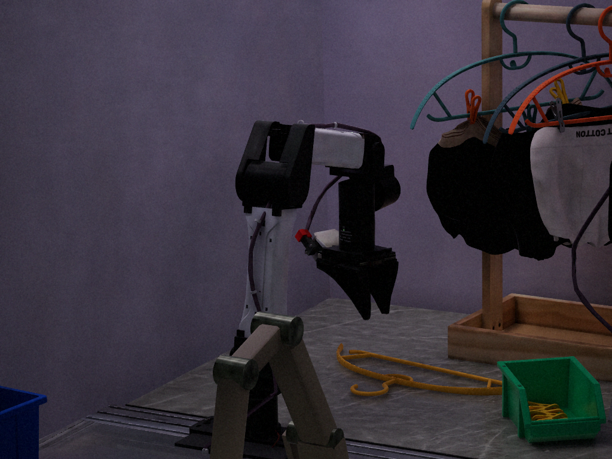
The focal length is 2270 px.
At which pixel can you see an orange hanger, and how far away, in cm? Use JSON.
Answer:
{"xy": [597, 67], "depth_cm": 359.7}

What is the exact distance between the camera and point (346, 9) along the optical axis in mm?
4026

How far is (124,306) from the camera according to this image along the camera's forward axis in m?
3.55

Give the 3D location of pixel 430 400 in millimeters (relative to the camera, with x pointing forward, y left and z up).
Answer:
(3528, -193, -266)

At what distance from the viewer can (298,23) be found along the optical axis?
3.98 m

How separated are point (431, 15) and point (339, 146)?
0.59m

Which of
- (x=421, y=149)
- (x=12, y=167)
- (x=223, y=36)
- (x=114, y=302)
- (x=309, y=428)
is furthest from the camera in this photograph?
(x=421, y=149)

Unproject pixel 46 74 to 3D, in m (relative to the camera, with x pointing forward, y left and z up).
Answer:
(3.325, 0.380, 0.227)

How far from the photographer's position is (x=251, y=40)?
3.84 m

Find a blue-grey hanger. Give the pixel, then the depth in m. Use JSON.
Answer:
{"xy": [511, 94], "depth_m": 3.604}

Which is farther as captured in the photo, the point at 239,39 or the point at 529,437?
the point at 239,39

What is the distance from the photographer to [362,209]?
3536mm

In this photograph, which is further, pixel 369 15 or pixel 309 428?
pixel 369 15

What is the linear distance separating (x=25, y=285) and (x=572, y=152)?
90.3cm

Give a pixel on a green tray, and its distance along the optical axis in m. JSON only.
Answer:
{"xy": [583, 419], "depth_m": 3.297}

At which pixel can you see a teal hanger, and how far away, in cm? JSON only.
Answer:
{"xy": [446, 79], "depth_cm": 365.7}

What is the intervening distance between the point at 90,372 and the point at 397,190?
56.9 centimetres

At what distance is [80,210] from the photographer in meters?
3.43

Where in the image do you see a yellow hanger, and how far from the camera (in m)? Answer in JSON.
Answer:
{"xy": [403, 382], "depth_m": 3.601}

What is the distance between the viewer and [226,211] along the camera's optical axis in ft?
12.48

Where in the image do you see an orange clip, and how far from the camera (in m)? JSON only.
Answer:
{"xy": [474, 115], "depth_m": 3.689}

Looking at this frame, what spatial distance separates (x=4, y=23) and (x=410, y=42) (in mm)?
968

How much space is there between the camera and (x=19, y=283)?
3307 mm
